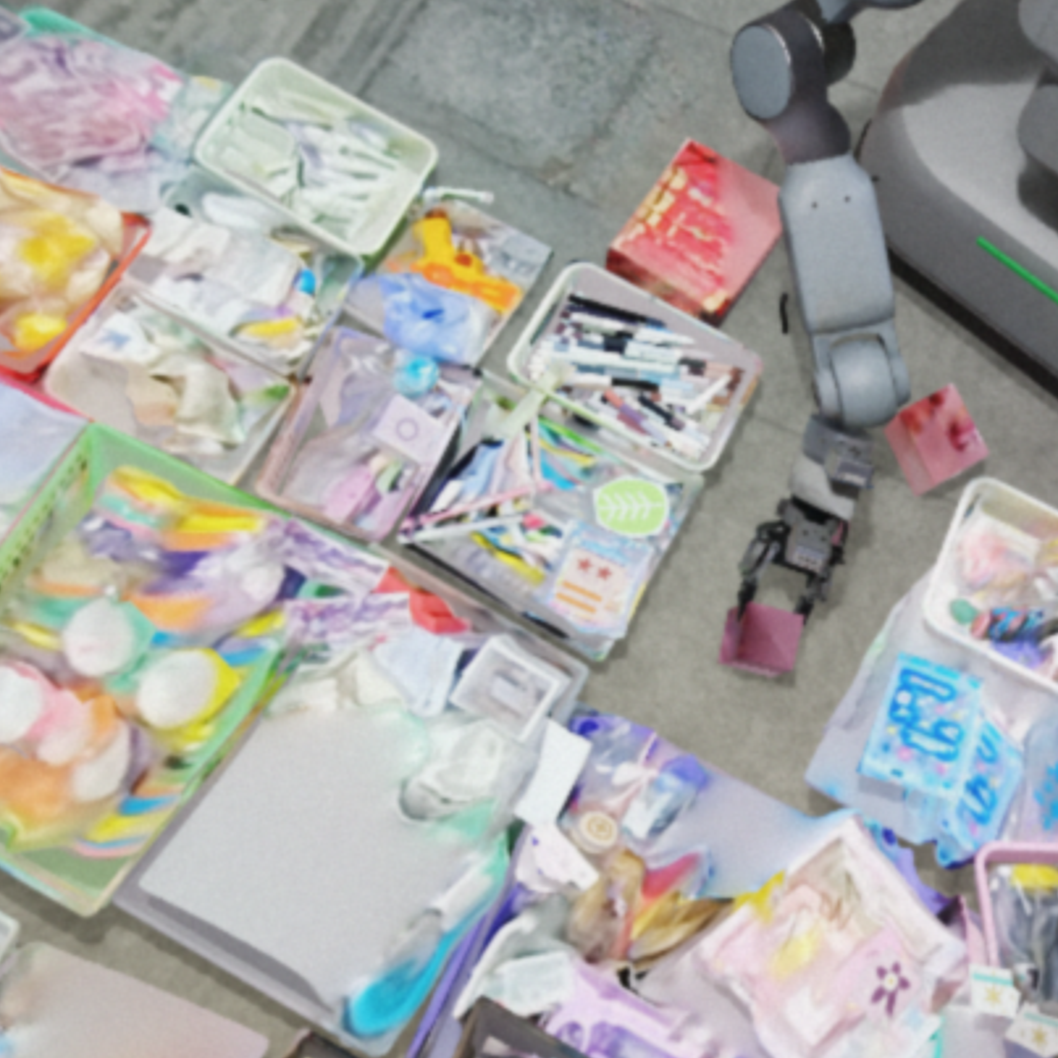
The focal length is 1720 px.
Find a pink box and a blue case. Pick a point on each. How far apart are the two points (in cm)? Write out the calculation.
Pink box: at (767, 655), depth ≈ 184.6 cm
Blue case: at (904, 736), depth ≈ 171.2 cm
Gap in the image plane ≈ 12.5 cm
Depth gap = 184.6 − 171.2 = 13.4 cm
Distance = √(gap in the image plane² + depth gap²) = √(12.5² + 13.4²) = 18.3 cm
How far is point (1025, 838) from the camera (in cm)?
176.3
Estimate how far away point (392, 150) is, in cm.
217.3
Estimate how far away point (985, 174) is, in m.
1.90
